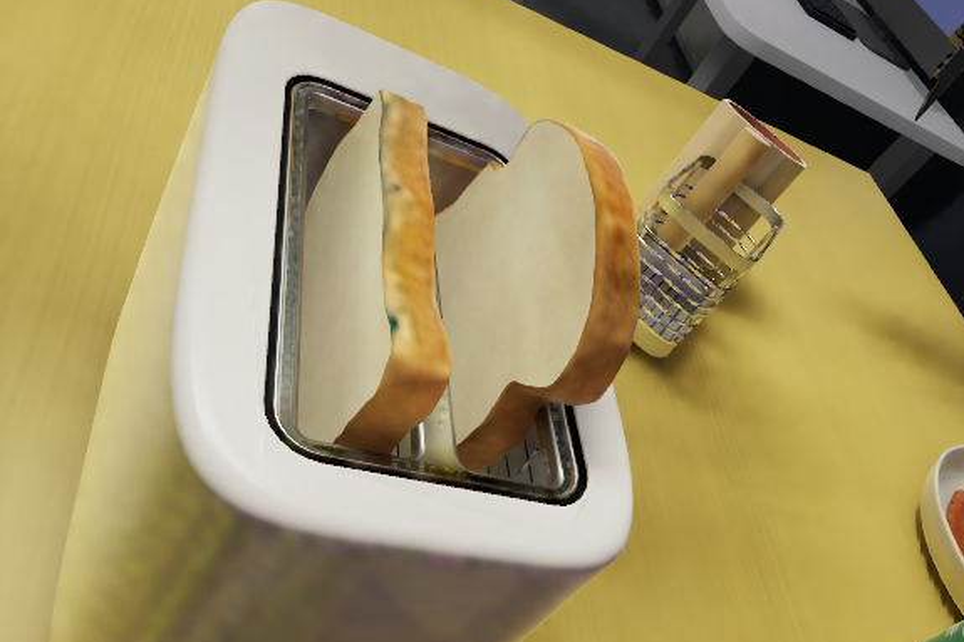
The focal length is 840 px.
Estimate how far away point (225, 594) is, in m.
0.193
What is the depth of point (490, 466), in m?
0.268
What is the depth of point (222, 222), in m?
0.218
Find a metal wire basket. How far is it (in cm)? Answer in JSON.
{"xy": [668, 322], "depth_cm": 60.7}
